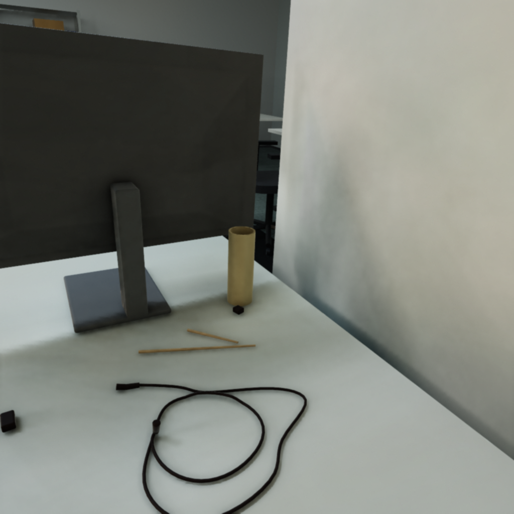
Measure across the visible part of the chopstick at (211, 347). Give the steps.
Real size ≈ 17.2 cm
Opposite edges: (138, 351), (255, 346)
Size in pixels = √((255 − 138)² + (351 − 346)²) = 117 px
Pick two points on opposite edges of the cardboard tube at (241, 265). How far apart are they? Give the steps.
Real size ≈ 4.5 cm
Opposite edges: (228, 265), (253, 266)
Size in pixels = √((253 − 228)² + (266 − 265)²) = 25 px
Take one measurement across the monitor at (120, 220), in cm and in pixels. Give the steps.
Real size ≈ 43.4 cm
Opposite edges: (114, 325), (131, 38)
Size in pixels = √((131 − 114)² + (325 − 38)²) = 288 px
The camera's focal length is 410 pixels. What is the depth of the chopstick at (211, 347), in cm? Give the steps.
Distance from the camera = focal length × real size / size in pixels = 410 × 17.2 / 117 = 60.3 cm
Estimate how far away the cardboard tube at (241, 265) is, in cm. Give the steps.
Distance from the camera = focal length × real size / size in pixels = 410 × 4.5 / 25 = 73.8 cm
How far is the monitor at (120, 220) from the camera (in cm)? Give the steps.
Distance from the camera = focal length × real size / size in pixels = 410 × 43.4 / 288 = 61.8 cm
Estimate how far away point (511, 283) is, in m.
0.45
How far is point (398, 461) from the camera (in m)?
0.44
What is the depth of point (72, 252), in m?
0.64
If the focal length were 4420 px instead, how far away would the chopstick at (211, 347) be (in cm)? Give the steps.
Distance from the camera = focal length × real size / size in pixels = 4420 × 17.2 / 117 = 649.8 cm
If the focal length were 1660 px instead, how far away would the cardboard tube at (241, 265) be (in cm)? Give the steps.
Distance from the camera = focal length × real size / size in pixels = 1660 × 4.5 / 25 = 298.8 cm
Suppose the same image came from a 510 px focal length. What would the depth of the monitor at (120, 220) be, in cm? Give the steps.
Distance from the camera = focal length × real size / size in pixels = 510 × 43.4 / 288 = 76.9 cm
